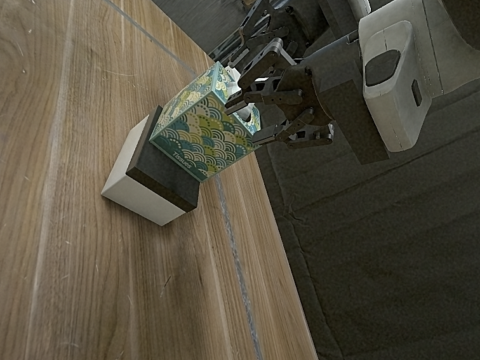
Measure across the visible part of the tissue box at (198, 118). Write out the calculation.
Real span: about 14.0 cm
Edges: (177, 93), (234, 163)
Apparent span = sqrt((234 - 177)^2 + (163 - 93)^2) = 90 px
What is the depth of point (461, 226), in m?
0.59
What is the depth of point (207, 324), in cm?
43.5
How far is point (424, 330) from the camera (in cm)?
58.0
